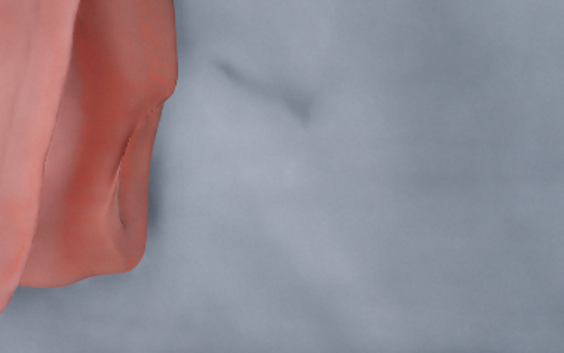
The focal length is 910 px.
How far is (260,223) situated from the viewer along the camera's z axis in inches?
8.06

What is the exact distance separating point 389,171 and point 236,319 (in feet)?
0.160

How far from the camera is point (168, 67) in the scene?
166 millimetres

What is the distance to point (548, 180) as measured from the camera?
0.221 metres

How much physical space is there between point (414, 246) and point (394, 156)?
0.075 ft

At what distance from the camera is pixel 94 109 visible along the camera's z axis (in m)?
0.156

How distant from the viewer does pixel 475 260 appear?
0.725 ft

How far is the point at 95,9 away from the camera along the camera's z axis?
0.160 m

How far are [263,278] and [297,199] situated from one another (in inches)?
0.78

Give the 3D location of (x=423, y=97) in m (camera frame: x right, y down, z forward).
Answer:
(0.032, -0.018, 0.208)

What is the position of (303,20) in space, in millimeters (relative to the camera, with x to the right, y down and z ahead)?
(5, -34, 196)

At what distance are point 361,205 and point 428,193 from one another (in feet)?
0.054

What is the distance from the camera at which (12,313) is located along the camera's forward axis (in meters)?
0.195

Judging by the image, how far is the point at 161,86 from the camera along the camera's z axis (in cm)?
16.5

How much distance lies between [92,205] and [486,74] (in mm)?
100

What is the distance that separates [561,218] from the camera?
0.736 ft

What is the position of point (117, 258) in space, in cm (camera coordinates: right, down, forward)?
(-3.1, 1.5, 16.9)
